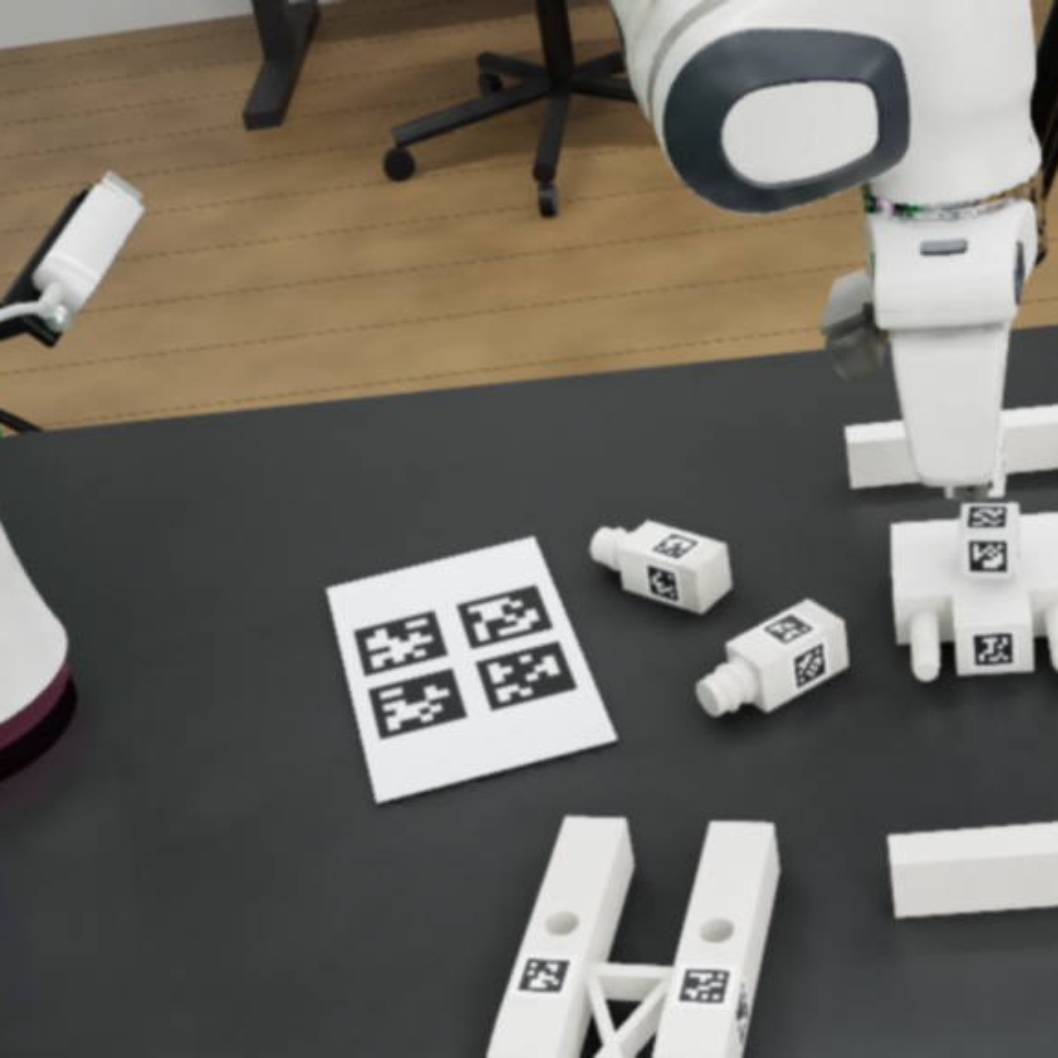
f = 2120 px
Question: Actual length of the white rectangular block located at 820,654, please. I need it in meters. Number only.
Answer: 0.087

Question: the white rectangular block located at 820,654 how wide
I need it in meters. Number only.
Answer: 0.041

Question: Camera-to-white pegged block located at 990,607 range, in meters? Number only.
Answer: 1.092

